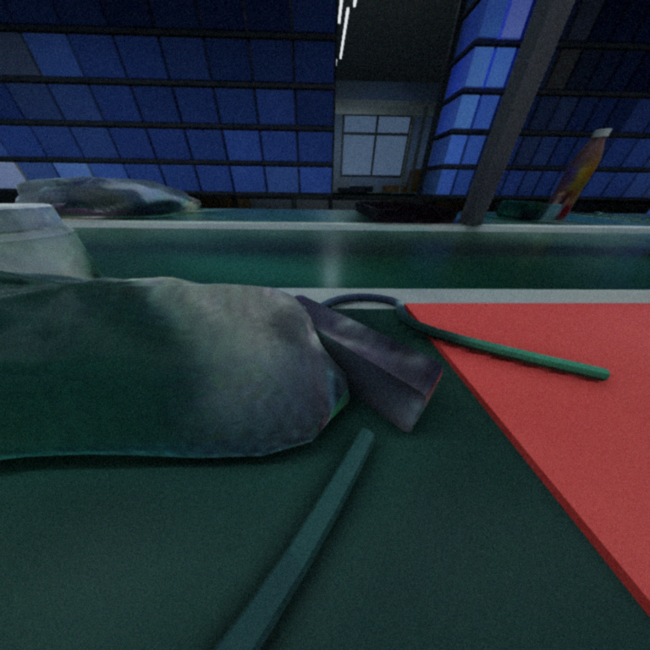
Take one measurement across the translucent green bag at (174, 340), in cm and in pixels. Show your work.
Real size ≈ 6.6 cm
Opposite edges: (174, 277), (174, 456)
Apparent size = 456 − 277 = 179 px
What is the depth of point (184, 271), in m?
0.243
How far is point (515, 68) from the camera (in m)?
0.358
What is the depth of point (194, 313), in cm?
6.5
